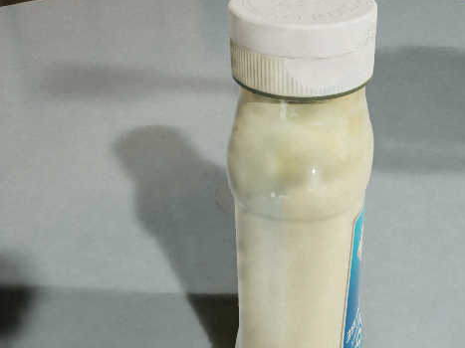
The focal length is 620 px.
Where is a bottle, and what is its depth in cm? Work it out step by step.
Pixel: (323, 182)
Edges: (234, 209), (364, 209)
Size in the image = 364 - 234 = 130 px
Actual size ≈ 3.7 cm
Distance = focal length × actual size / size in the image = 620 × 3.7 / 130 = 17.6 cm
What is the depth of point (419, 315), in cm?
25.2
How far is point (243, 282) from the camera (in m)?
0.19
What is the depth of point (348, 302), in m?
0.19
